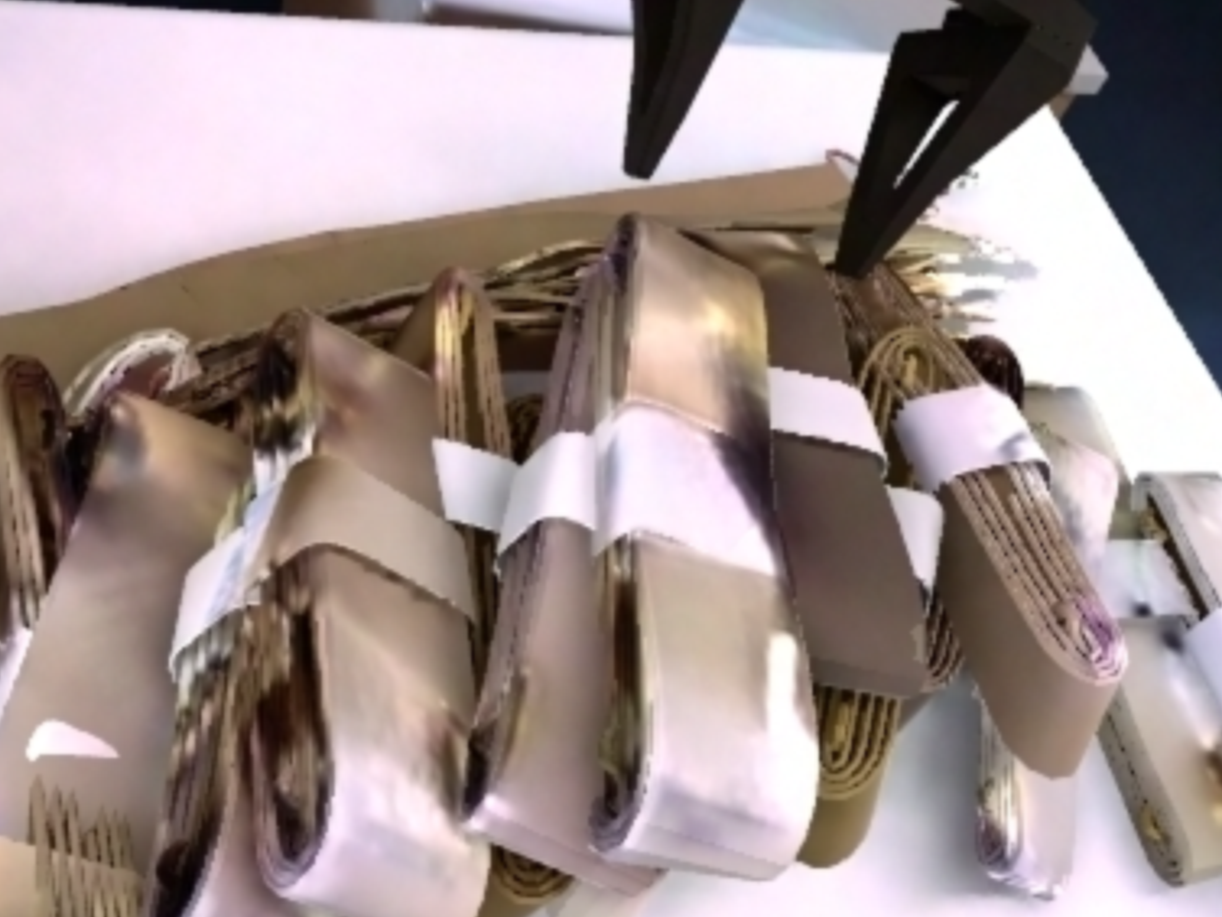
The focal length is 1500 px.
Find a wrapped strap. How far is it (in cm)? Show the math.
Location: (697, 531)
Endpoints: (591, 545), (782, 547)
Apparent size = √((782 - 591)² + (547 - 545)²) = 191 px
True size ≈ 4.9 cm
Depth = focal length · true size / apparent size = 1500 · 4.9 / 191 = 38.5 cm
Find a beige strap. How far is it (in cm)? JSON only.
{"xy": [823, 183], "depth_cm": 67.0}
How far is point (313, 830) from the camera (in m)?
0.294
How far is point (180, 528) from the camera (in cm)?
38.3
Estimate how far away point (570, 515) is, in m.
0.362
